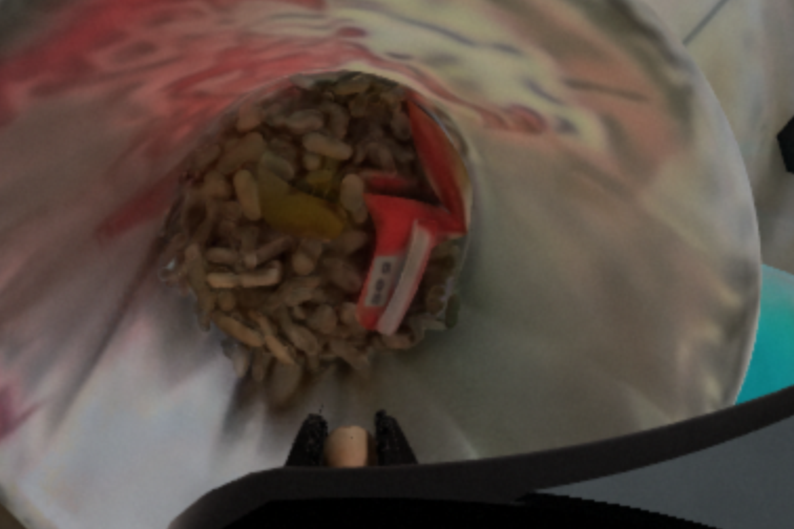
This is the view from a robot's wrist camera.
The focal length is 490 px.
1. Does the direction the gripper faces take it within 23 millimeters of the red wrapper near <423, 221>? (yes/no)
No.
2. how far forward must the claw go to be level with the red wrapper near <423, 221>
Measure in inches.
Around 6 inches.
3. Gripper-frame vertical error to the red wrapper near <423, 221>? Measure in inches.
Down by 1 inch.
